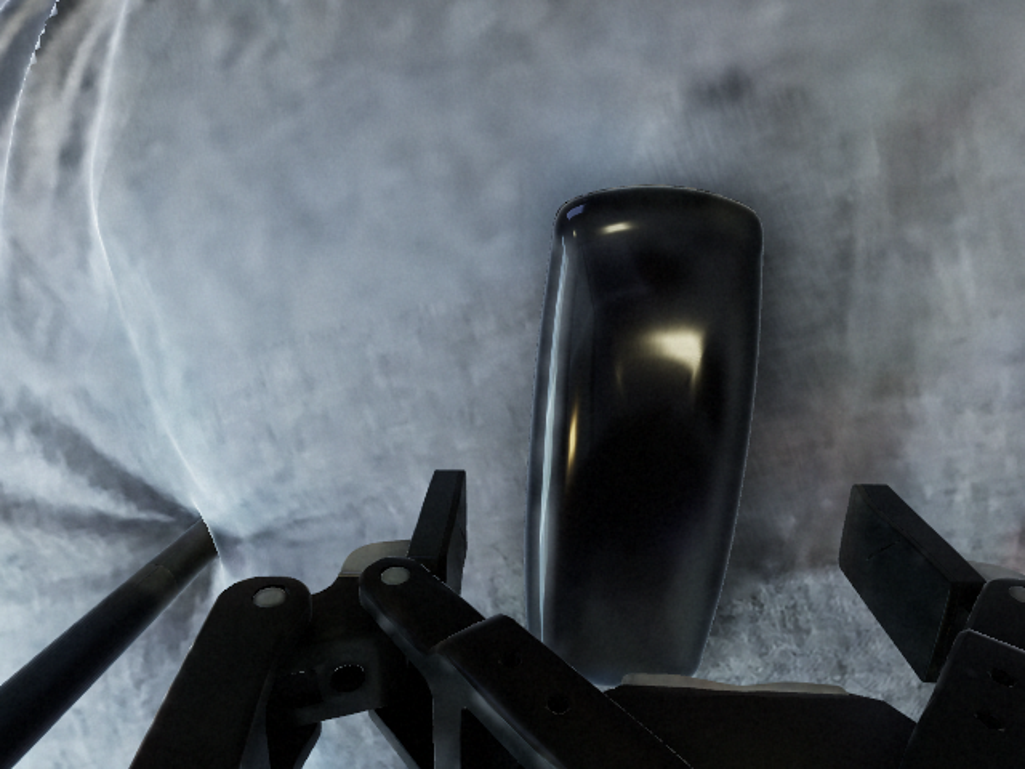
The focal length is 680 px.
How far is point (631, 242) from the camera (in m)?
0.176
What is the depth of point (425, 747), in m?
0.105
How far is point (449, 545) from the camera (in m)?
0.122
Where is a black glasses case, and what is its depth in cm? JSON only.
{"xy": [639, 564], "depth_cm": 20.1}
